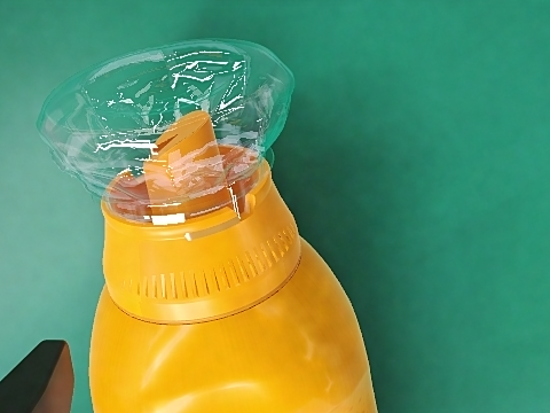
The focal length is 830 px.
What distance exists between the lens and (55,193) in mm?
261

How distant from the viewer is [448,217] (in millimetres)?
290

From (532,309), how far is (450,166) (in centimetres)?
7.4

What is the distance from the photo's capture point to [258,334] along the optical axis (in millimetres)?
218

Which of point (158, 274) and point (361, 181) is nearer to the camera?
point (158, 274)

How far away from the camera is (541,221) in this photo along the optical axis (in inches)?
11.72

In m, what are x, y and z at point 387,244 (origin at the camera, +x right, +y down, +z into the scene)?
(0.039, 0.013, 0.291)

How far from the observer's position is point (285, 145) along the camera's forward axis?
26.6cm

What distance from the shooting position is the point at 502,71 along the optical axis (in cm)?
26.7

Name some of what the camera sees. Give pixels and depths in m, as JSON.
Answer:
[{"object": "clear bottle cap", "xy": [146, 156], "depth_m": 0.188}]

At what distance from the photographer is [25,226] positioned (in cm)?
26.4

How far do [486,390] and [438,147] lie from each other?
112 mm

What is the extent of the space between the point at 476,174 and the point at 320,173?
0.055 m

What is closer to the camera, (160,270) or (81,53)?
(160,270)

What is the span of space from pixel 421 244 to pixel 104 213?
0.398 ft

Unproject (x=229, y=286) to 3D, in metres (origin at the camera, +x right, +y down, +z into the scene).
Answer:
(-0.012, 0.020, 0.214)

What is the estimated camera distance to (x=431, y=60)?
0.261 metres

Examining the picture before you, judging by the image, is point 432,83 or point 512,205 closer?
point 432,83
